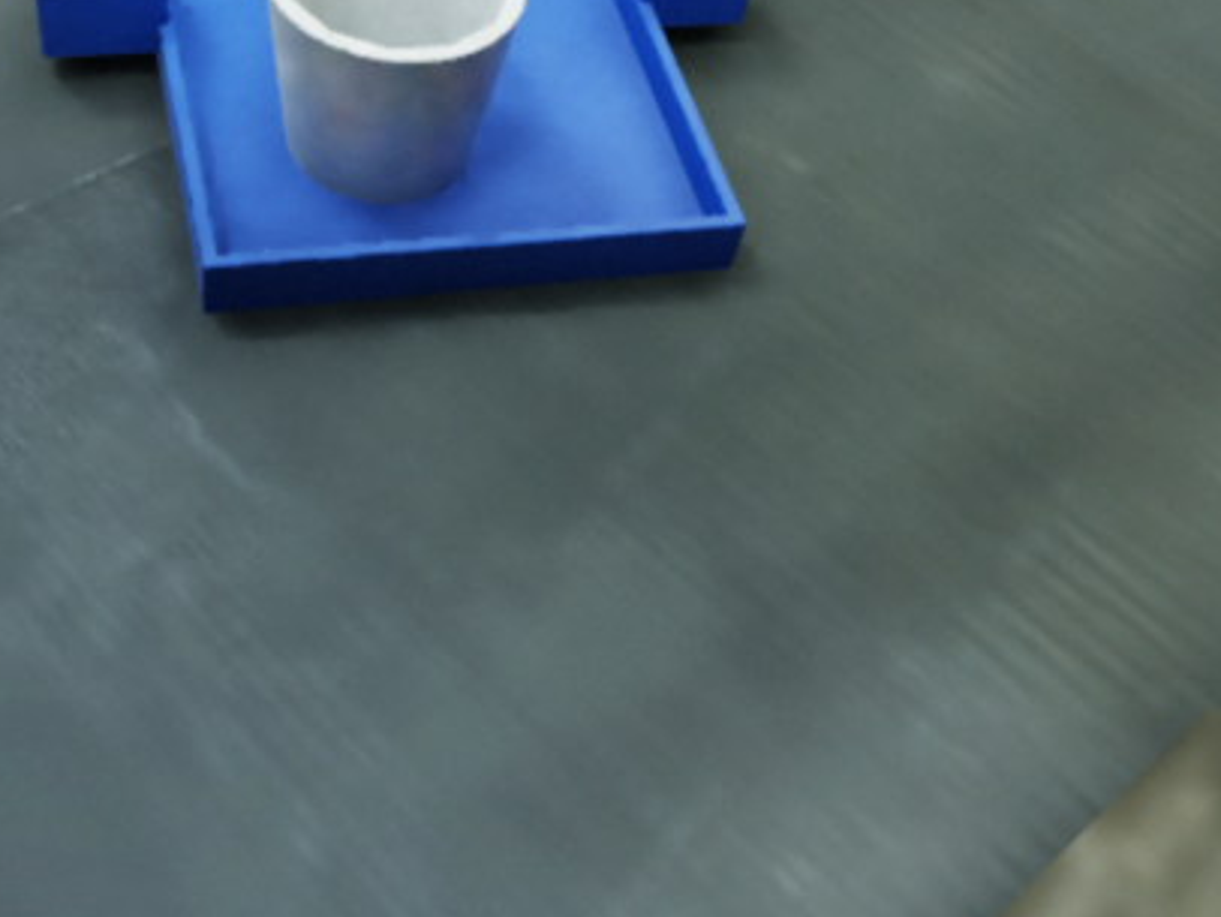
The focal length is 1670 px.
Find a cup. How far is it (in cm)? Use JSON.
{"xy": [416, 64], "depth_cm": 27.8}
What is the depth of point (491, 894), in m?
0.239
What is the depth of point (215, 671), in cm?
25.4
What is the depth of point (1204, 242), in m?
0.340
